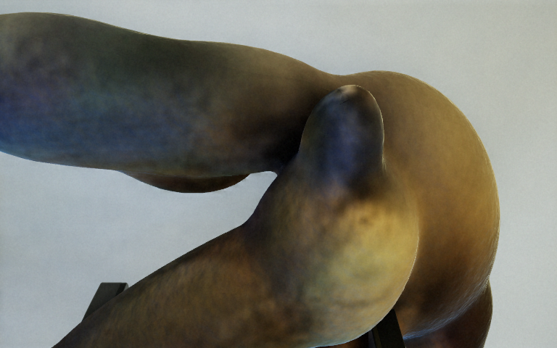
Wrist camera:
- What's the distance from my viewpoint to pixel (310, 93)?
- The camera sees pixel (310, 93) at a depth of 12.6 cm.
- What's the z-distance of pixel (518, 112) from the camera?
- The range from the camera to pixel (518, 112) is 20.2 cm.
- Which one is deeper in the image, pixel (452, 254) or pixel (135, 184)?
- Out of pixel (135, 184) and pixel (452, 254), the one further from the camera is pixel (135, 184).
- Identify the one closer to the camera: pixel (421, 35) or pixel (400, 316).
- When pixel (421, 35) and pixel (400, 316) are compared by distance to the camera, the closer is pixel (400, 316).
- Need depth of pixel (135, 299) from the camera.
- Pixel (135, 299) is at a depth of 12.5 cm.
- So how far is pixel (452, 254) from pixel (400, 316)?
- Measured in 3D, the distance from pixel (452, 254) to pixel (400, 316) is 2.0 cm.
